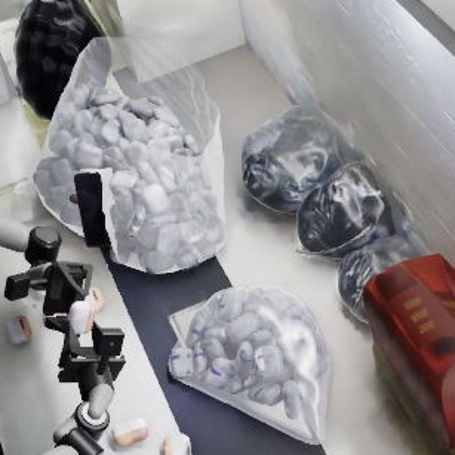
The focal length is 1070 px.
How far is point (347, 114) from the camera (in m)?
2.008
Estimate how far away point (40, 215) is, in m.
2.294
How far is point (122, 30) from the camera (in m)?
2.476
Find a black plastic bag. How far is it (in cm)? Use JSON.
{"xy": [271, 169], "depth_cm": 205.9}
